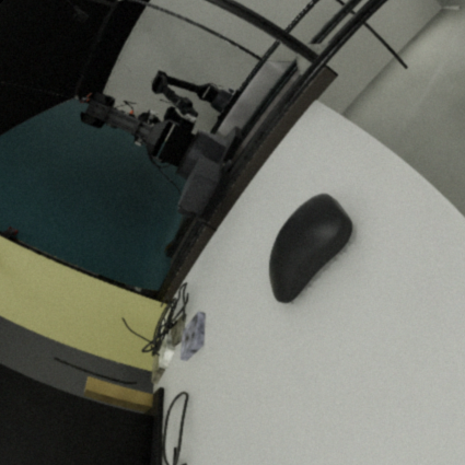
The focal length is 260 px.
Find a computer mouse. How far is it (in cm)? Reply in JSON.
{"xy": [312, 241], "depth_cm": 18.8}
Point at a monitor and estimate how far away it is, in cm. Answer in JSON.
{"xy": [86, 463], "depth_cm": 29.4}
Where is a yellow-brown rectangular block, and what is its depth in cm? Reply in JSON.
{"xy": [135, 400], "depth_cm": 45.2}
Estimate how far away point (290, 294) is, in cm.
21.4
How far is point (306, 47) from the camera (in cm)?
31.6
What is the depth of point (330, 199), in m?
0.199
